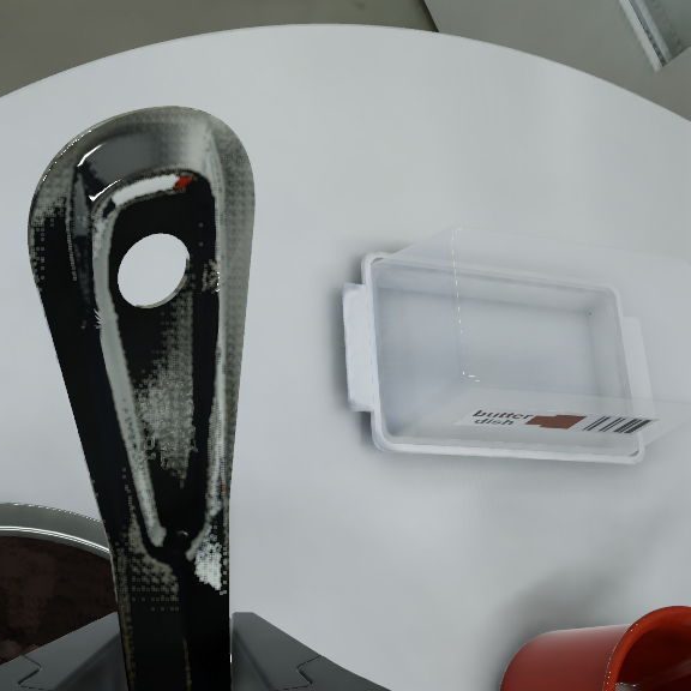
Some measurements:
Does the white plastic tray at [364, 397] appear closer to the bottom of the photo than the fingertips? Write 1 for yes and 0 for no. 0
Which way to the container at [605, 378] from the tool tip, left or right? right
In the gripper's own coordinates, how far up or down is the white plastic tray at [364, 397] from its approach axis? down by 4.2 cm
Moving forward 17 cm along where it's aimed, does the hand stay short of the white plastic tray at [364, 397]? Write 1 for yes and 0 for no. 1
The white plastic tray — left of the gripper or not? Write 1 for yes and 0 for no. 0
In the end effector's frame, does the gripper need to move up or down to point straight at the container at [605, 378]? down
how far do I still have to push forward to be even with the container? 24.4 cm
